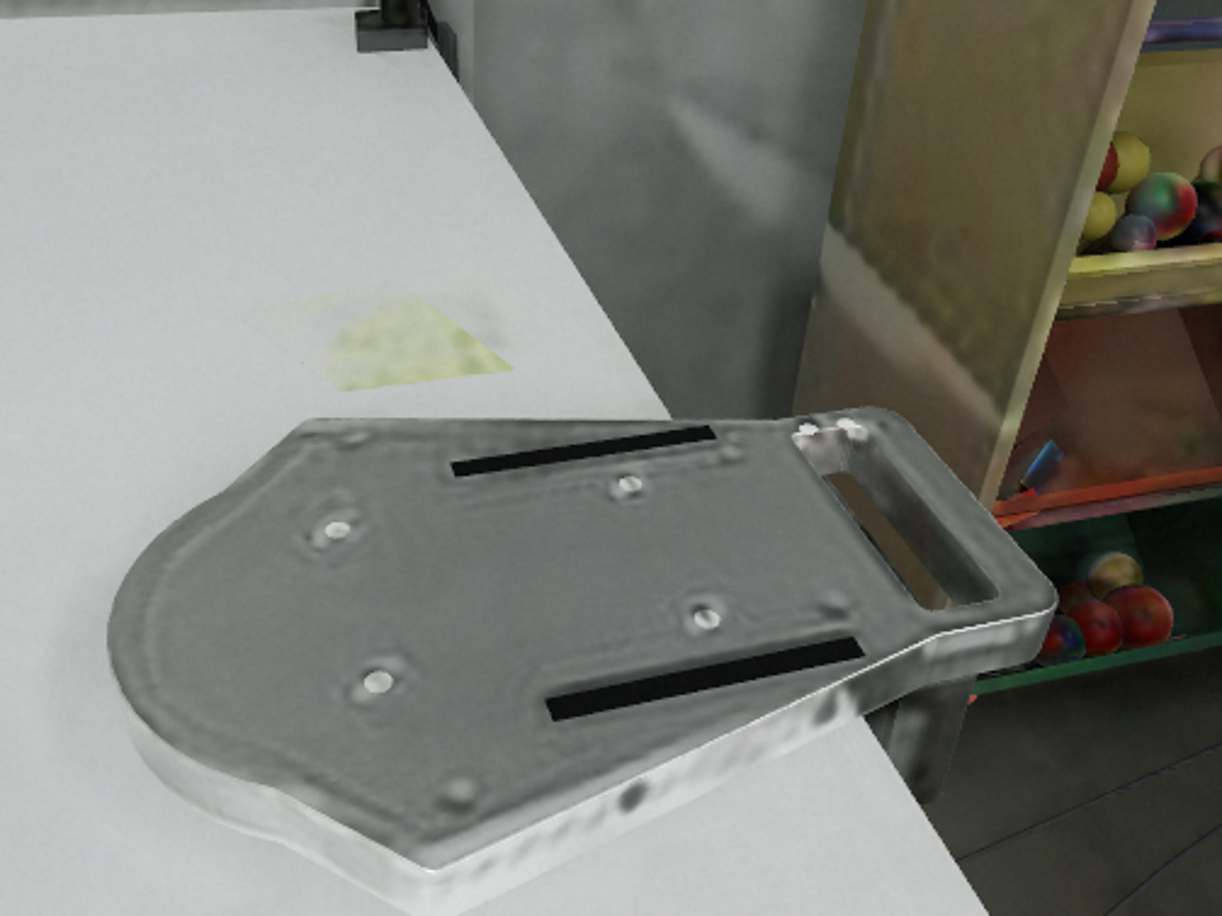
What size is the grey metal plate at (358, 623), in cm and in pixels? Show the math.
Real size ≈ 27.3 cm
Edges: (112, 676), (1032, 659)
Apparent size = sqrt((1032 - 112)^2 + (676 - 659)^2) = 920 px
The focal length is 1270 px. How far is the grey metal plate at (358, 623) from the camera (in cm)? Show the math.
Depth = focal length * real size / apparent size = 1270 * 27.3 / 920 = 37.7 cm
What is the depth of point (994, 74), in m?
0.82
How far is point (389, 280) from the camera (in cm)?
57.2
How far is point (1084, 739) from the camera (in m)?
1.38
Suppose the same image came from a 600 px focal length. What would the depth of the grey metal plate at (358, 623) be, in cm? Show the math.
Depth = focal length * real size / apparent size = 600 * 27.3 / 920 = 17.8 cm
